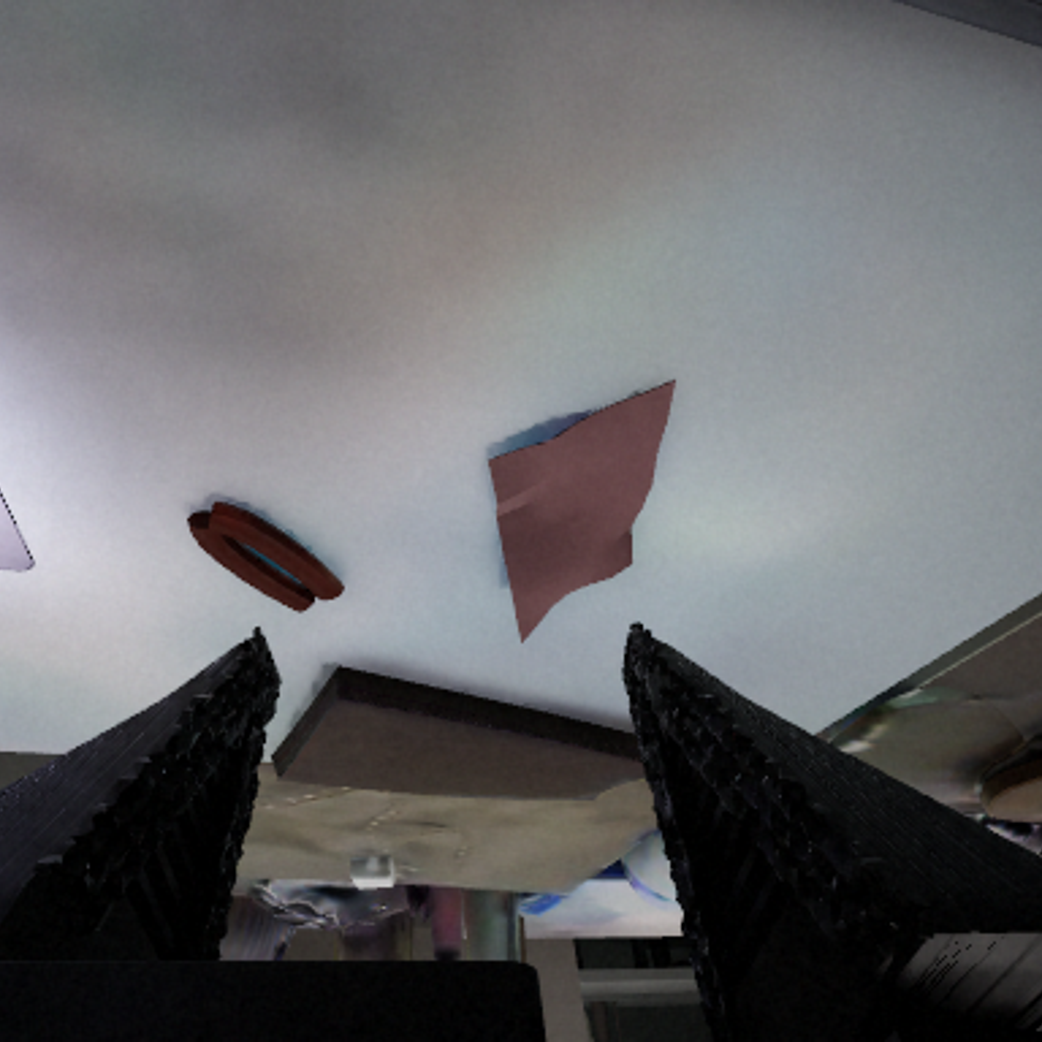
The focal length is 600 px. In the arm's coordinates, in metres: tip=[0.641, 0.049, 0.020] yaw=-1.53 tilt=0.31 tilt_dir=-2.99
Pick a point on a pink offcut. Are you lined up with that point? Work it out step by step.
Pink offcut: at (587, 465)
Where the gripper would land: (437, 368)
Offset right in the picture ≈ 0.060 m
Offset up in the picture ≈ -0.041 m
Picture right, in the arm's axes = (cos(yaw), sin(yaw)) = (cos(-1.53), sin(-1.53)) = (0.041, -0.999)
Picture up, in the arm's axes = (-sin(yaw), cos(yaw)) = (0.999, 0.041)
Move = offset right · picture right + offset up · picture up = 0.060 · (0.041, -0.999) + (-0.041) · (0.999, 0.041) = (-0.038, -0.062) m
New position = tip + move = (0.641, 0.049) + (-0.038, -0.062) = (0.603, -0.013) m
Length of the move = √((-0.038)² + (-0.062)²) = 0.073 m
Lined up (within 0.02 m)? 0.073 ≥ 0.02, so no
